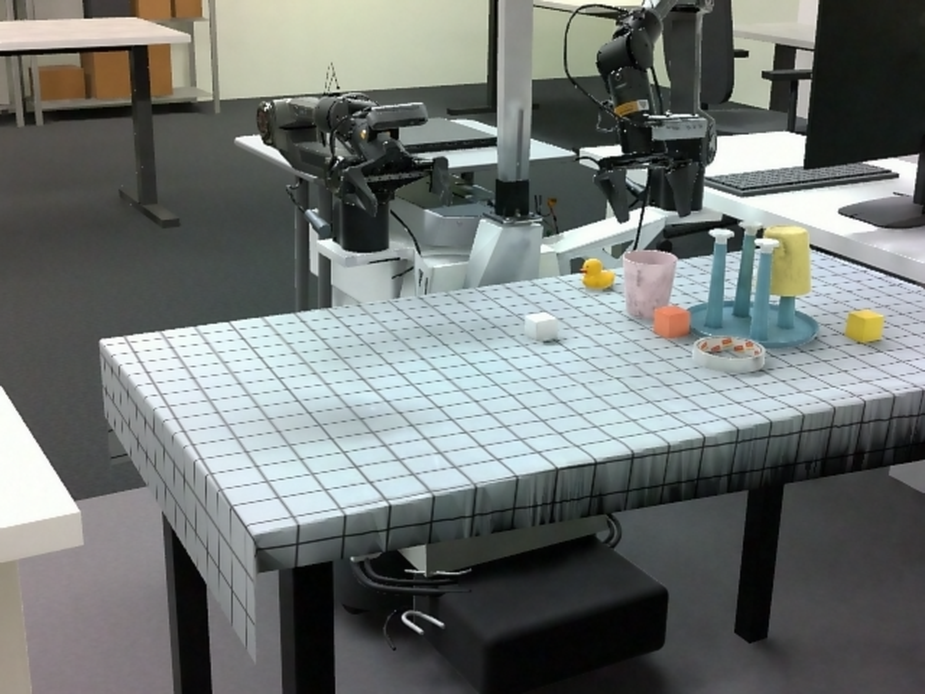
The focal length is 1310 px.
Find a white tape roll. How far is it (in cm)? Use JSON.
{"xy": [708, 359], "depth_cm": 163.8}
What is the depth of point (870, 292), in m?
1.97
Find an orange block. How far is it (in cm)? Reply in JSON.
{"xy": [674, 320], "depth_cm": 173.8}
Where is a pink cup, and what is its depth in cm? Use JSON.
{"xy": [645, 291], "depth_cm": 180.3}
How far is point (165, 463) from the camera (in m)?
1.47
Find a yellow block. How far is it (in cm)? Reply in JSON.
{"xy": [862, 327], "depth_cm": 174.1}
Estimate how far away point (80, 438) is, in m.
3.15
